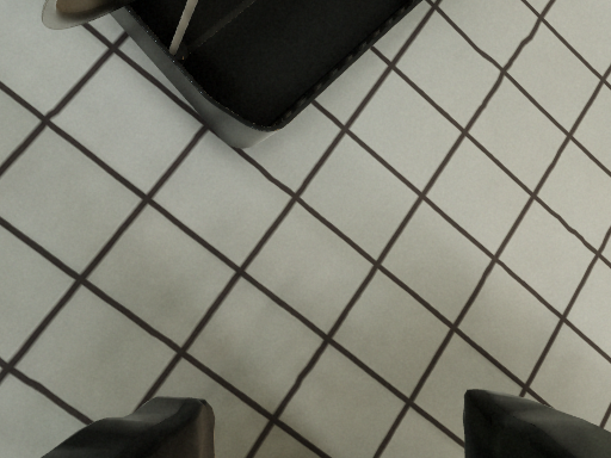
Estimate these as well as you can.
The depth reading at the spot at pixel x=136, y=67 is 11 inches.
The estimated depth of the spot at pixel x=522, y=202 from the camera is 13 inches.
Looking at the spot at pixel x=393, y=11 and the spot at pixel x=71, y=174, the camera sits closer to the spot at pixel x=71, y=174.
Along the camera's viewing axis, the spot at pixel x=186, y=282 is 11 inches out.
